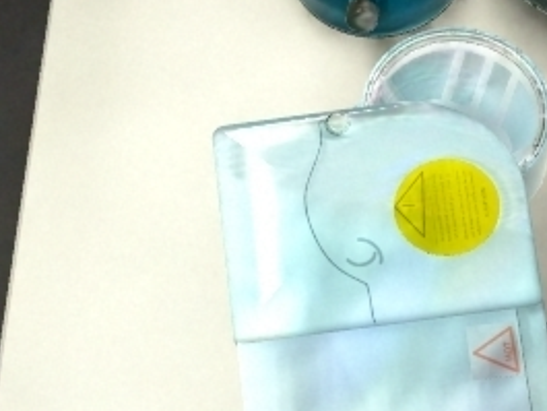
- How far does pixel 234,269 lie from the point of view of this shot? Reply in plain English.
- The camera sees pixel 234,269 at a depth of 5.5 ft.
- Quick check: how far is pixel 234,269 from pixel 3,174? Reply in plain English.
- The distance from pixel 234,269 to pixel 3,174 is 3.8 ft.
- Compute the depth of pixel 3,174 in camera coordinates. Reply in plain English.
- Pixel 3,174 is at a depth of 9.2 ft.
- Can you tell how far pixel 393,269 is from the camera? Reply in plain English.
- Pixel 393,269 appears at a camera distance of 5.5 ft.
